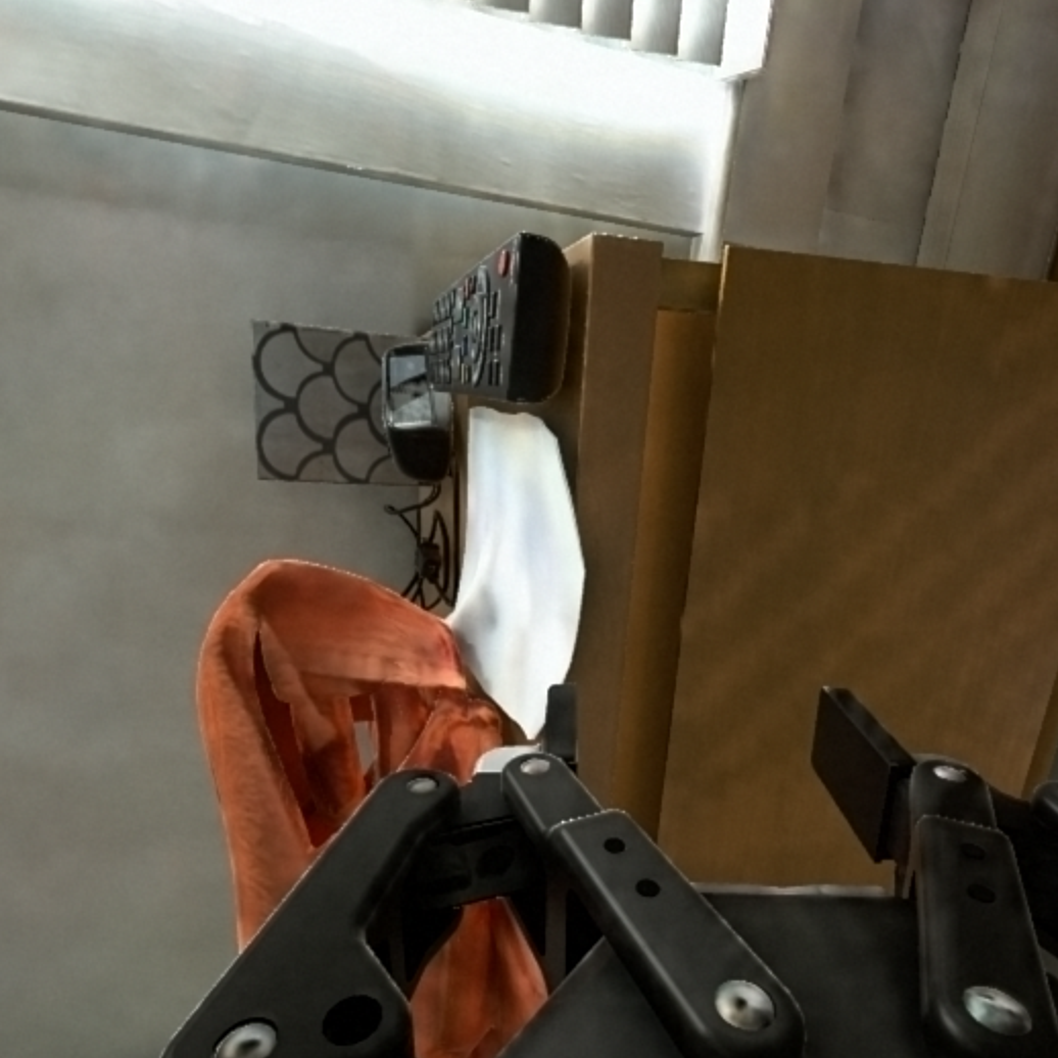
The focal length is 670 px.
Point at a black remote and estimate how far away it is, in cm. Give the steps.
Position in the image: (497, 350)
Opposite edges: (490, 400), (511, 237)
Span in pixels = √((511 − 490)² + (400 − 237)²) = 164 px
Real span ≈ 4.9 cm
Distance = focal length × real span / span in pixels = 670 × 4.9 / 164 = 20.0 cm
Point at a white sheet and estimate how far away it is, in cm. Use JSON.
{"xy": [530, 544], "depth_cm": 26.5}
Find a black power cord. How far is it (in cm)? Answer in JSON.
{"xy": [425, 566], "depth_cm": 50.9}
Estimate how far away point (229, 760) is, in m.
0.28
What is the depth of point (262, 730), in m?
0.29
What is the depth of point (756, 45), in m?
0.57
